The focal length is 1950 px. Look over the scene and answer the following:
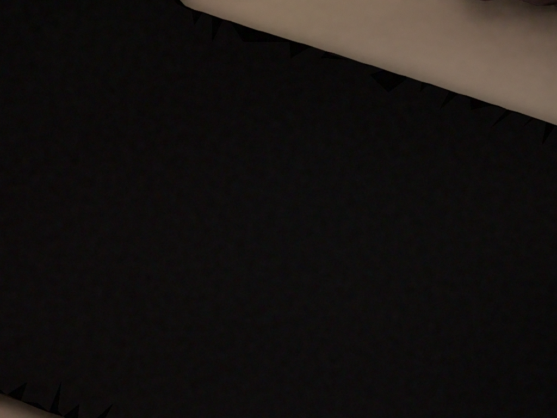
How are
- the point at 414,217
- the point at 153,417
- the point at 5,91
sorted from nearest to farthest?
the point at 153,417 < the point at 414,217 < the point at 5,91

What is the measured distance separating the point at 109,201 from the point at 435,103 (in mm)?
156

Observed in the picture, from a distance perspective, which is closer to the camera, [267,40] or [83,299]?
[83,299]

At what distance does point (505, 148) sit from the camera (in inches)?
34.35

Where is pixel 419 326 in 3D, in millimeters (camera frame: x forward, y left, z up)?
(811, -59, -49)

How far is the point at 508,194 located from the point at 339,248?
0.080 m

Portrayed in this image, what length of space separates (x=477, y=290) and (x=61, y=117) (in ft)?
0.696

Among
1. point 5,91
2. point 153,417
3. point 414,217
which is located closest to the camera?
point 153,417

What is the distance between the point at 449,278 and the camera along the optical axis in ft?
2.712

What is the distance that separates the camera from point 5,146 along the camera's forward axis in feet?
2.906

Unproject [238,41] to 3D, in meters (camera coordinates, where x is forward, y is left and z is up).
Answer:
(0.923, 0.019, 0.079)

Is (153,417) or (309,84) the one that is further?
(309,84)

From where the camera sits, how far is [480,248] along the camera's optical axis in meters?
0.836

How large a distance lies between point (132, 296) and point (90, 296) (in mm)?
18

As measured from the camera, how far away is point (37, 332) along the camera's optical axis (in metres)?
0.819

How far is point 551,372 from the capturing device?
0.794 metres

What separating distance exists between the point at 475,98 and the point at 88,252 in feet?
0.631

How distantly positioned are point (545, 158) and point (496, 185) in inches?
1.08

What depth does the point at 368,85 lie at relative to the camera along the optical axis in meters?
0.901

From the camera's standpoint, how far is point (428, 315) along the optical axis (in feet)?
2.674

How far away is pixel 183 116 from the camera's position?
0.893 meters

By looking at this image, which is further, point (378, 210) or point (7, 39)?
point (7, 39)

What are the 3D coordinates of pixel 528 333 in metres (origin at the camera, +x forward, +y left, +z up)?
(0.807, -0.104, -0.052)
